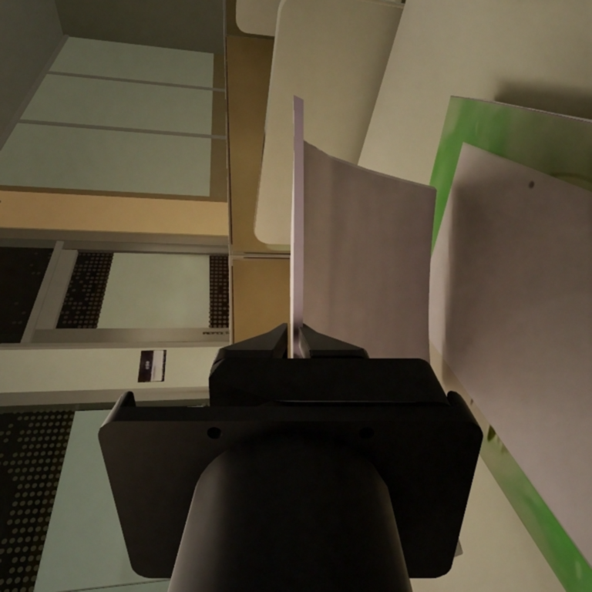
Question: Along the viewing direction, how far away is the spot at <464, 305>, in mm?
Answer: 415 mm

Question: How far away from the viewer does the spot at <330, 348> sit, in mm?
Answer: 140 mm

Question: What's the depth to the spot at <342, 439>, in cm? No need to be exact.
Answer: 11 cm

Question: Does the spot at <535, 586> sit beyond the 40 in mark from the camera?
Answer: No

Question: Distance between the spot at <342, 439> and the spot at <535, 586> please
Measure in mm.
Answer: 414 mm

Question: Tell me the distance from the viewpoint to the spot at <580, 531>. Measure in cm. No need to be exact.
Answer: 28 cm

